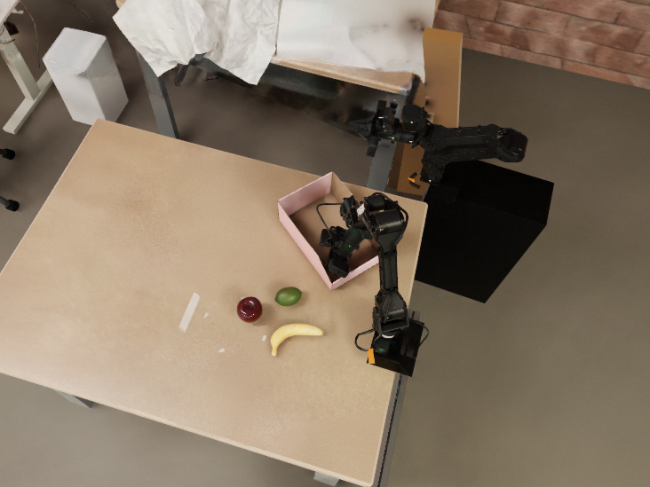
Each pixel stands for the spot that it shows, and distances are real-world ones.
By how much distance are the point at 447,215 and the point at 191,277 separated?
944mm

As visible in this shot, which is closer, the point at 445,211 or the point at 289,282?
the point at 289,282

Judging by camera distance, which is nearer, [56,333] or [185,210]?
[56,333]

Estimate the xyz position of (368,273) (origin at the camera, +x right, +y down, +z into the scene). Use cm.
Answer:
(13.5, 9.4, 179.4)

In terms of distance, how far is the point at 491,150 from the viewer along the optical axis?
1688 mm

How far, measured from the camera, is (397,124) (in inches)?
68.55

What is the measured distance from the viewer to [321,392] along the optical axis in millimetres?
1610

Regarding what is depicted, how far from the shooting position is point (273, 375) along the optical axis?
162.4 centimetres

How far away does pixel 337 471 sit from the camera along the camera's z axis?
1.515 metres

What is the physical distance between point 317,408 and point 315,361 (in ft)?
0.435

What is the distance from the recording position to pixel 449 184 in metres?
1.901

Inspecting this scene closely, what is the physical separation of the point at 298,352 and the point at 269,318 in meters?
0.135

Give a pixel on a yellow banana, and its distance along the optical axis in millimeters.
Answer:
(310, 328), 1662 millimeters

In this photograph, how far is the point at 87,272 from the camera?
174.1 centimetres

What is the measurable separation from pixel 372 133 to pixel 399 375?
0.726m

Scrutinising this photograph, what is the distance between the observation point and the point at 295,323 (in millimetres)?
1702

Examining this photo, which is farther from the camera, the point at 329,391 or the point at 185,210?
the point at 185,210

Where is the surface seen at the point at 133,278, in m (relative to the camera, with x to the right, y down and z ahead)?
(-0.587, 0.106, 1.741)
